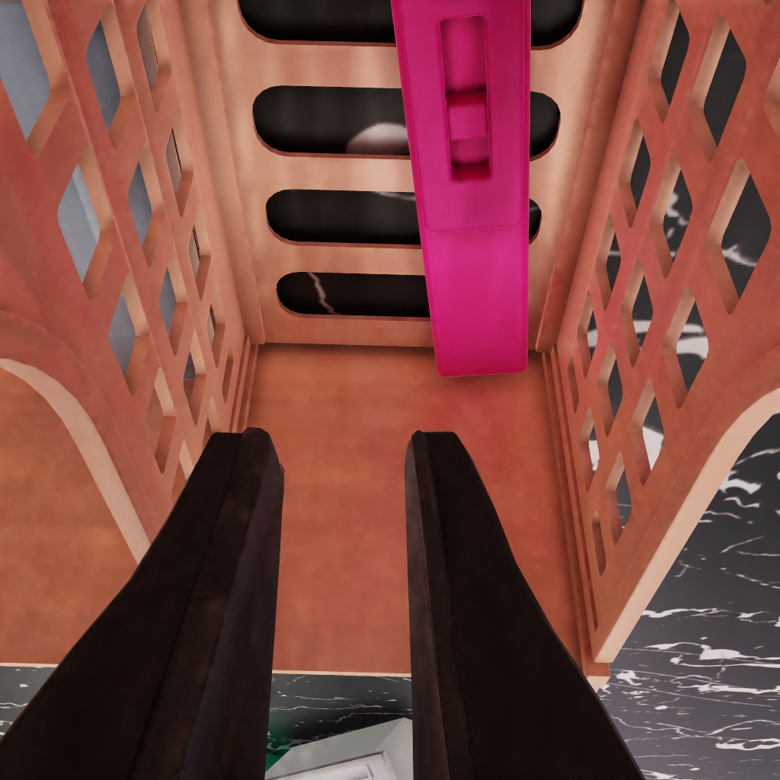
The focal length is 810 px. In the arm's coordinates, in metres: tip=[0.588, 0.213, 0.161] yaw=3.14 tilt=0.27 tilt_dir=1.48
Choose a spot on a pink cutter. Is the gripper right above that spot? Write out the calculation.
Pink cutter: pixel (445, 43)
Where the gripper would land: (373, 117)
Gap right in the image ≈ 0.013 m
Gap up in the image ≈ 0.025 m
Image right, in the arm's axes = (cos(yaw), sin(yaw)) = (cos(3.14), sin(3.14)) = (-1.000, 0.002)
Image up, in the arm's axes = (-sin(yaw), cos(yaw)) = (-0.002, -1.000)
Move = gap right * image right + gap up * image up = 0.013 * (-1.000, 0.002) + 0.025 * (-0.002, -1.000) = (-0.013, -0.025) m
New position = tip + move = (0.588, 0.213) + (-0.013, -0.025) = (0.575, 0.188) m
Length of the move = sqrt((-0.013)^2 + (-0.025)^2) = 0.028 m
Lined up (within 0.02 m)? 0.028 >= 0.02, so no
